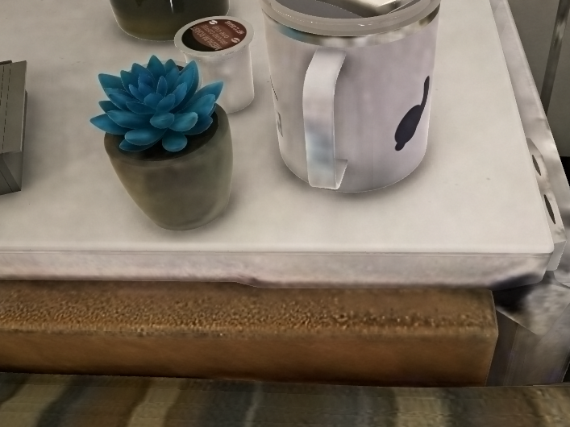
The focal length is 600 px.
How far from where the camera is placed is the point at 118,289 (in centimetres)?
35.4

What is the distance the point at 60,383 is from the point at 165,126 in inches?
6.44

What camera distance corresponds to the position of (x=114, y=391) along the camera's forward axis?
332 millimetres

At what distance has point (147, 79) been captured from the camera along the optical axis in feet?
0.951

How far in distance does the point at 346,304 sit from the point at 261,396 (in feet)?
0.220

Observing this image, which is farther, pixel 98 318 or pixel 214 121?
pixel 98 318

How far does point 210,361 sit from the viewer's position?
1.131 ft

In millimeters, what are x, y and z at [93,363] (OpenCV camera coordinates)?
(-111, 89, 360)

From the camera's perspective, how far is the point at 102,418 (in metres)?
0.309

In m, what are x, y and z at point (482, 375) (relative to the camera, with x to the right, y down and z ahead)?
(0.112, 0.092, 0.329)

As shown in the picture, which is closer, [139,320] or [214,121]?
[214,121]

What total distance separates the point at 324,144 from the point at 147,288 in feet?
0.472

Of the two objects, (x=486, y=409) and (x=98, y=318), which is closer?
(x=486, y=409)

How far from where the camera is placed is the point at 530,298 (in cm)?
32.2

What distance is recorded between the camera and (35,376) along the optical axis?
35.4 cm

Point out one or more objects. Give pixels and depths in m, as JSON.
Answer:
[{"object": "white container", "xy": [355, 84], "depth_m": 0.284}, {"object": "blue plant", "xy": [159, 138], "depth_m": 0.293}]

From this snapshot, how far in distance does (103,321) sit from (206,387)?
0.221 feet

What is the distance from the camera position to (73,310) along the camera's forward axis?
34.6cm
